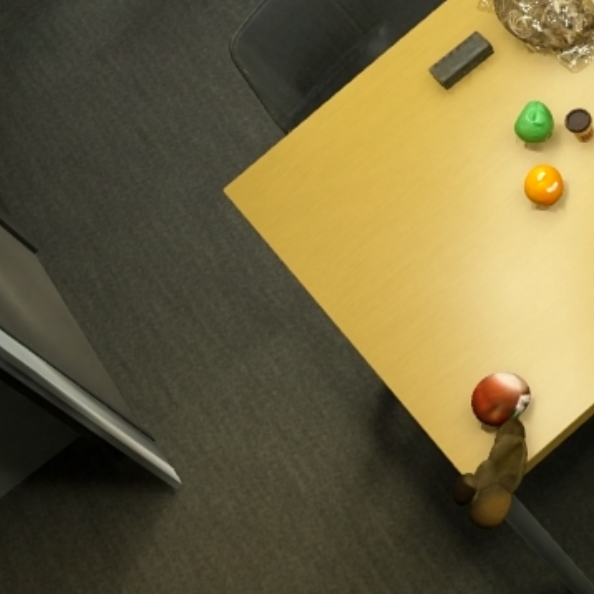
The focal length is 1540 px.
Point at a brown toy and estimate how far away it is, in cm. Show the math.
Location: (500, 463)
Opposite edges: (469, 513), (525, 444)
Span in the image = √((525 - 469)² + (513 - 444)²) = 89 px
Actual span ≈ 15.2 cm
Distance from the camera = focal length × actual span / span in the image = 1540 × 15.2 / 89 = 263.0 cm
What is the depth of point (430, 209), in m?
2.981
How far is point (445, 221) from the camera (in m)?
2.959
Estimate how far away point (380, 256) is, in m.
2.966
